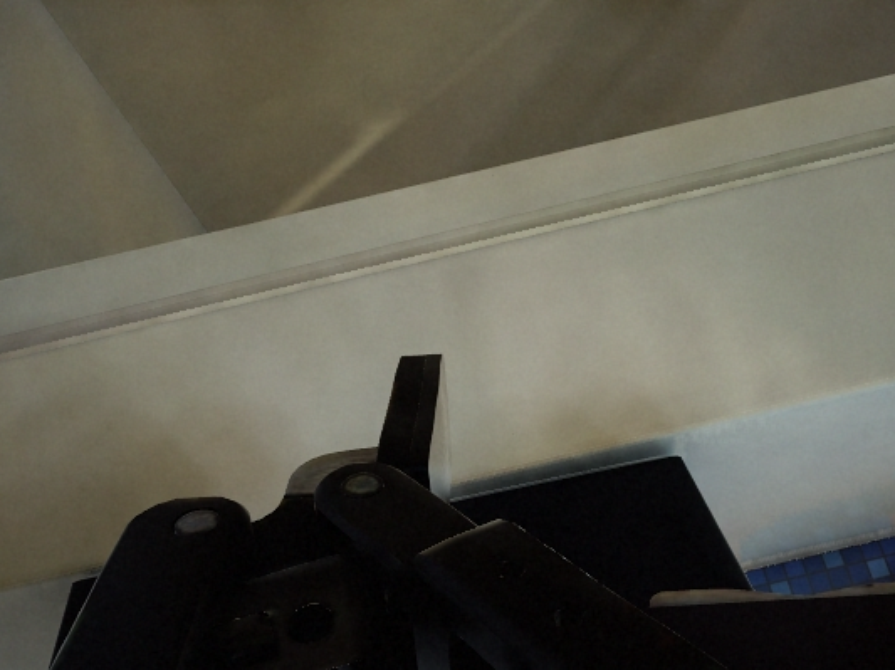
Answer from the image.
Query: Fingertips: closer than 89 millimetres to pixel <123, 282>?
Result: No.
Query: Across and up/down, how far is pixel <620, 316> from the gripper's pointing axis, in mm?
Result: Left: 1 millimetre / down: 15 millimetres.
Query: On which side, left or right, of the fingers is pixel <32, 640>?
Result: Left.
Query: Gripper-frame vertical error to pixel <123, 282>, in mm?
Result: Move 26 millimetres down.
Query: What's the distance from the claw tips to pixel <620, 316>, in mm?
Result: 67 millimetres.
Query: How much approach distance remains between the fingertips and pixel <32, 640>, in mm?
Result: 58 millimetres.
